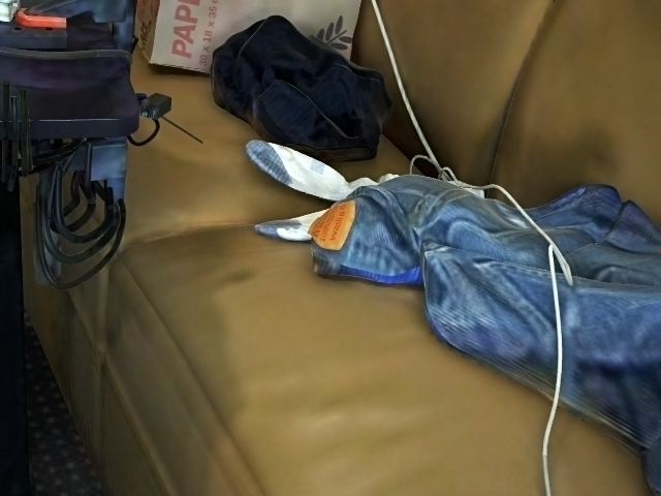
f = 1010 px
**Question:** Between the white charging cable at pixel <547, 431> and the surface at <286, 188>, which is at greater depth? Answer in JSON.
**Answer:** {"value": "surface at <286, 188>"}

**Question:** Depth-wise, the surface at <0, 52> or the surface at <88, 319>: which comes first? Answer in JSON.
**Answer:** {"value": "surface at <0, 52>"}

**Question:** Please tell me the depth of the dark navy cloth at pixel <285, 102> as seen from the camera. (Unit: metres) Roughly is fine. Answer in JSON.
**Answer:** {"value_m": 1.3}

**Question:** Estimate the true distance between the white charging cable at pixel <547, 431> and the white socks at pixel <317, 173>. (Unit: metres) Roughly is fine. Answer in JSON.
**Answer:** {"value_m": 0.5}

